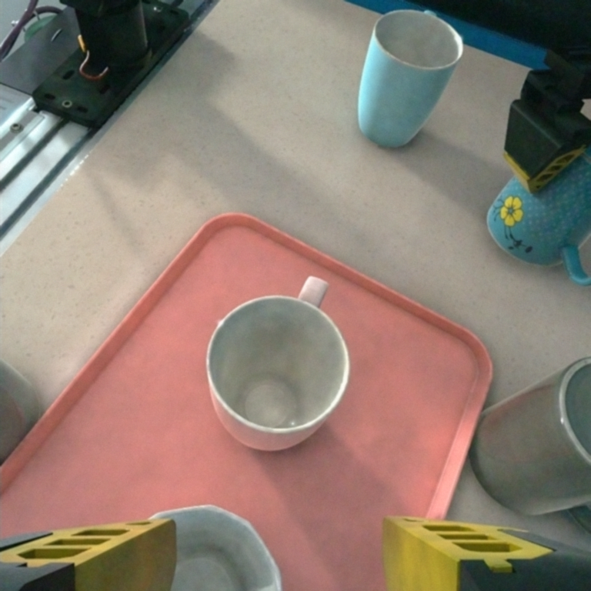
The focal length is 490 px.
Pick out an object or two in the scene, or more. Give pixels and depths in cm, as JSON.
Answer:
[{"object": "light blue mug", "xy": [415, 78], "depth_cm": 42.9}, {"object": "pale pink mug", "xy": [275, 390], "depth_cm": 36.5}]

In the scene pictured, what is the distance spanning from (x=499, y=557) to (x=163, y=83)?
54.3 cm

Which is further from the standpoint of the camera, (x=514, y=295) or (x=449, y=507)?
(x=514, y=295)

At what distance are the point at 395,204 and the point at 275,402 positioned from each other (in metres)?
0.23

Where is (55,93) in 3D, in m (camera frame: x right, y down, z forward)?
(-0.230, -0.194, 0.474)

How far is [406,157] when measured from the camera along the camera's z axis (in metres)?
0.51

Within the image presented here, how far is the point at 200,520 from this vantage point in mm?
253

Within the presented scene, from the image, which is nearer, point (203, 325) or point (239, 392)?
point (239, 392)

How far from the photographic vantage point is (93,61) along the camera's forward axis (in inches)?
19.56

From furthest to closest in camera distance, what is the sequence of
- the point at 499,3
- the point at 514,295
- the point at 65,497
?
the point at 499,3
the point at 514,295
the point at 65,497

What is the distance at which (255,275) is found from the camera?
0.42 metres

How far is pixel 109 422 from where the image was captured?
0.35m

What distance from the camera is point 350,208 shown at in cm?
47.1

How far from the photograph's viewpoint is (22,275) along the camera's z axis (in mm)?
395

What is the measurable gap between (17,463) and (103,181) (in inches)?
9.78

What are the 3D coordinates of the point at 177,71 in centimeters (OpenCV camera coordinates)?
(-12.7, -24.1, 53.1)

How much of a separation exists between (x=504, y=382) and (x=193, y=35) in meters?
0.49

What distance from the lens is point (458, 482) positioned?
1.184 ft
